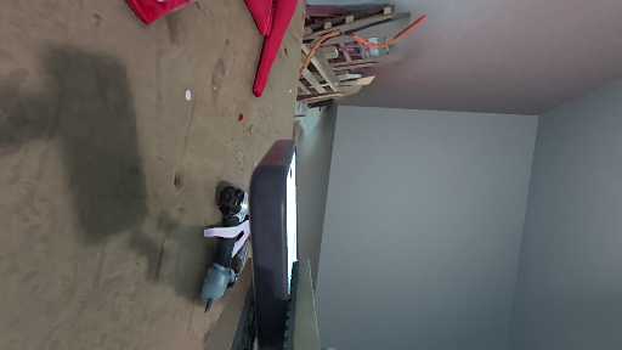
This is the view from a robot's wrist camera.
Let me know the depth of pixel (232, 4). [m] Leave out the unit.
0.487

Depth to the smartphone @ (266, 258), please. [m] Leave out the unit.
0.096

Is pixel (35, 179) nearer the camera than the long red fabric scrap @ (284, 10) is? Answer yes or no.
yes

